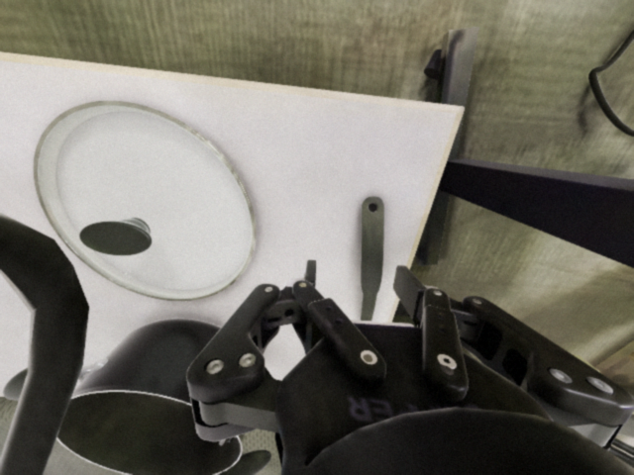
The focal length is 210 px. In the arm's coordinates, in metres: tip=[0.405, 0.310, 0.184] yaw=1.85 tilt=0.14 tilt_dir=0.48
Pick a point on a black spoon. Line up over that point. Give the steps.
Black spoon: at (370, 238)
Spot straight below the gripper: (340, 226)
Gap right in the picture ≈ 0.034 m
Gap up in the picture ≈ -0.006 m
Picture right, in the arm's axes = (cos(yaw), sin(yaw)) = (cos(1.85), sin(1.85)) = (-0.276, 0.961)
Picture up, in the arm's axes = (-sin(yaw), cos(yaw)) = (-0.961, -0.276)
Move = gap right × picture right + gap up × picture up = 0.034 × (-0.276, 0.961) + (-0.006) × (-0.961, -0.276) = (-0.004, 0.034) m
Goal = tip + move = (0.405, 0.310) + (-0.004, 0.034) = (0.401, 0.344) m
Length of the move = √((-0.004)² + 0.034²) = 0.034 m
Lined up before the move (within 0.02 m)? 0.034 ≥ 0.02, so no
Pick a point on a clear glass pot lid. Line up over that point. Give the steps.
Clear glass pot lid: at (123, 211)
Spot straight below the gripper: (340, 226)
Gap right in the picture ≈ -0.229 m
Gap up in the picture ≈ 0.019 m
Picture right, in the arm's axes = (cos(yaw), sin(yaw)) = (cos(1.85), sin(1.85)) = (-0.276, 0.961)
Picture up, in the arm's axes = (-sin(yaw), cos(yaw)) = (-0.961, -0.276)
Move = gap right × picture right + gap up × picture up = -0.229 × (-0.276, 0.961) + 0.019 × (-0.961, -0.276) = (0.045, -0.225) m
Goal = tip + move = (0.405, 0.310) + (0.045, -0.225) = (0.450, 0.085) m
Length of the move = √(0.045² + (-0.225)²) = 0.229 m
Lined up before the move (within 0.02 m)? 0.229 ≥ 0.02, so no
